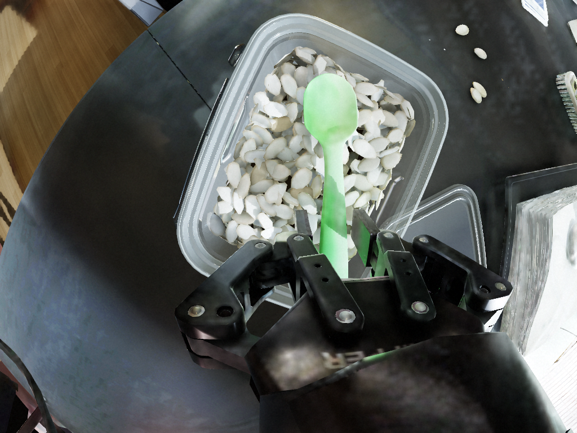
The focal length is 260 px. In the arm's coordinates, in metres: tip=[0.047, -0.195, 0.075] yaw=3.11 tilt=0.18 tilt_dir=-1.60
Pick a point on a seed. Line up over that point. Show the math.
Seed: pixel (253, 177)
Spot straight below the gripper: (326, 219)
Offset right in the image ≈ -0.049 m
Offset up in the image ≈ 0.030 m
Image right, in the arm's axes = (cos(yaw), sin(yaw)) = (cos(3.11), sin(3.11)) = (-1.000, 0.032)
Image up, in the arm's axes = (-sin(yaw), cos(yaw)) = (-0.032, -1.000)
Move = offset right × image right + offset up × image up = -0.049 × (-1.000, 0.032) + 0.030 × (-0.032, -1.000) = (0.048, -0.032) m
Goal = tip + move = (0.047, -0.195) + (0.048, -0.032) = (0.095, -0.227) m
Length of the move = √(0.048² + (-0.032)²) = 0.058 m
Lined up already (within 0.02 m)? 0.058 ≥ 0.02, so no
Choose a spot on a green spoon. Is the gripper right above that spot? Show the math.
Green spoon: pixel (338, 110)
Spot straight below the gripper: (326, 219)
Offset right in the image ≈ 0.008 m
Offset up in the image ≈ 0.074 m
Image right, in the arm's axes = (cos(yaw), sin(yaw)) = (cos(3.11), sin(3.11)) = (-1.000, 0.032)
Image up, in the arm's axes = (-sin(yaw), cos(yaw)) = (-0.032, -1.000)
Move = offset right × image right + offset up × image up = 0.008 × (-1.000, 0.032) + 0.074 × (-0.032, -1.000) = (-0.010, -0.074) m
Goal = tip + move = (0.047, -0.195) + (-0.010, -0.074) = (0.037, -0.269) m
Length of the move = √((-0.010)² + (-0.074)²) = 0.075 m
Lined up (within 0.02 m)? 0.075 ≥ 0.02, so no
